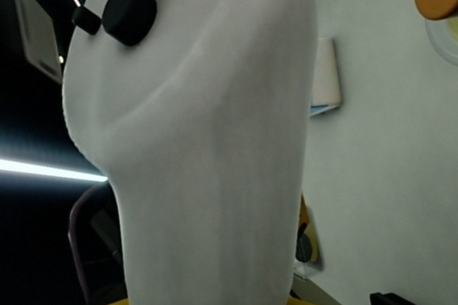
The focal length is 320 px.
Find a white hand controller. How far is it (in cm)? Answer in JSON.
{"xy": [188, 177], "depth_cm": 5.1}
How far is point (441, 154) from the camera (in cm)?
29.8
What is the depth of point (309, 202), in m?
0.679
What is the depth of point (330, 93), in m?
0.458
